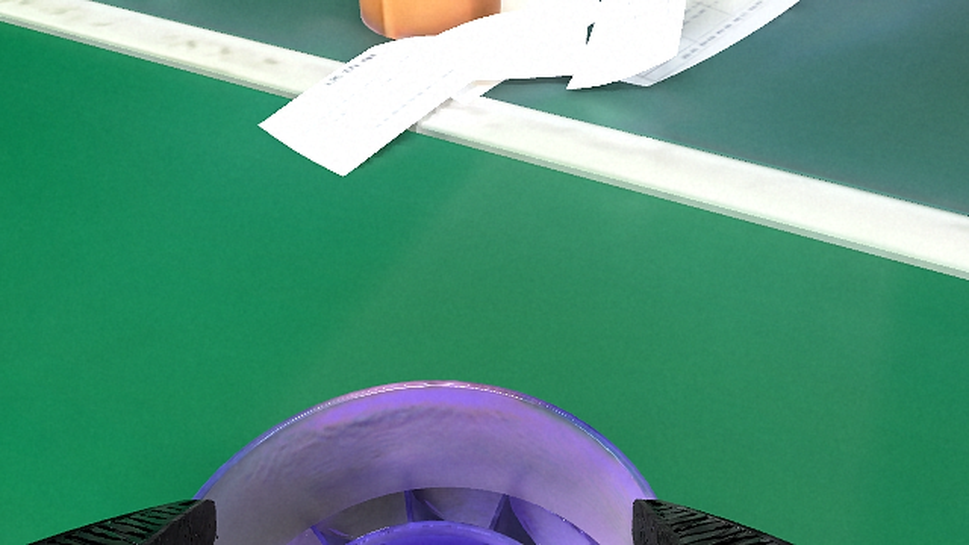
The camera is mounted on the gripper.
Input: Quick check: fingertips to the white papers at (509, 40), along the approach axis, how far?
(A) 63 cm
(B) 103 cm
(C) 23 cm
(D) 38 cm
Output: (D)
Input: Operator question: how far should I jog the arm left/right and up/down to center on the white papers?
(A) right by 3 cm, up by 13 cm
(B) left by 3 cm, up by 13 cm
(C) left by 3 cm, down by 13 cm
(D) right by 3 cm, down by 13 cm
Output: (A)
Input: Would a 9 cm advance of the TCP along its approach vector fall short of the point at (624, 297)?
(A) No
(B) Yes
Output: (B)
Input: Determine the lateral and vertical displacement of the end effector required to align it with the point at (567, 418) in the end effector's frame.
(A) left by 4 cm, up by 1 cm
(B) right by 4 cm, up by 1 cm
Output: (B)
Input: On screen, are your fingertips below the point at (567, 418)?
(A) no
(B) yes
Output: (B)
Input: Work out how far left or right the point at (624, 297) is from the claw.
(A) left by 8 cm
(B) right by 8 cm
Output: (B)
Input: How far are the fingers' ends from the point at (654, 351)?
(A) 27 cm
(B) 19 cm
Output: (B)
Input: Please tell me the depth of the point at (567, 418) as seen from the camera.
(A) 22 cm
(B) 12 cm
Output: (A)
